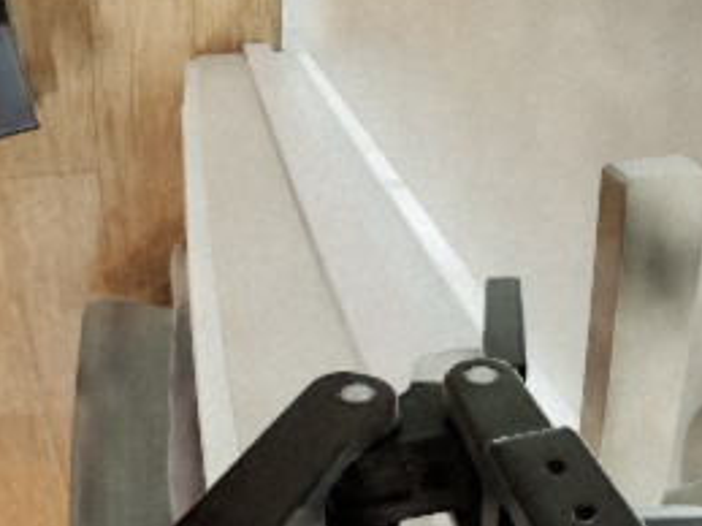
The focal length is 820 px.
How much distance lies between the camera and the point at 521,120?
367mm

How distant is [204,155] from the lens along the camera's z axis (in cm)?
67.8

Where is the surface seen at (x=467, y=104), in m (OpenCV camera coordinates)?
(0.063, -0.087, 0.439)

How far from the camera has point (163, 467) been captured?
86.7cm

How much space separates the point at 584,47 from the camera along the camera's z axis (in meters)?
0.29

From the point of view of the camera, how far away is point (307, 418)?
0.11 meters

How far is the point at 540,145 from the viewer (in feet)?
1.15

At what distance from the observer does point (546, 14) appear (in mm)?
324

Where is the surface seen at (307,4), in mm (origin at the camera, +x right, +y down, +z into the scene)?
(-59, -319, 978)

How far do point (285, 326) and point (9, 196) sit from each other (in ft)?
2.59

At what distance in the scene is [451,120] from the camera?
0.47 metres

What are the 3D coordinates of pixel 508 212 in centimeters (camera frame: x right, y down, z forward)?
(7.8, -2.5, 40.1)

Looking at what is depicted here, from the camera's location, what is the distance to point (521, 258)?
0.39 meters
